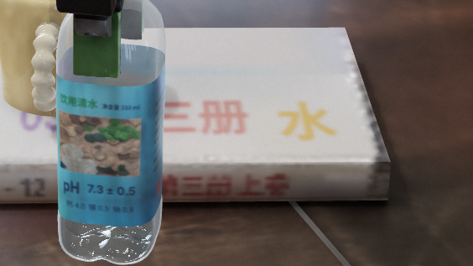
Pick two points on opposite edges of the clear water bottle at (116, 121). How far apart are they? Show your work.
Real size ≈ 5.6 cm
Edge pixels: (56, 121), (163, 121)
Size in pixels = 163 - 56 = 107 px
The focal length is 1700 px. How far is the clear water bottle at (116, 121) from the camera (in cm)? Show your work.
Depth = focal length × real size / size in pixels = 1700 × 5.6 / 107 = 89.0 cm
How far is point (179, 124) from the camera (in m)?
1.179
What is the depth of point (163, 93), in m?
0.895
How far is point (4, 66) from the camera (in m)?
1.194
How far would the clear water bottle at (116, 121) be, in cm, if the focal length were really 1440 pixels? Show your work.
Depth = focal length × real size / size in pixels = 1440 × 5.6 / 107 = 75.4 cm
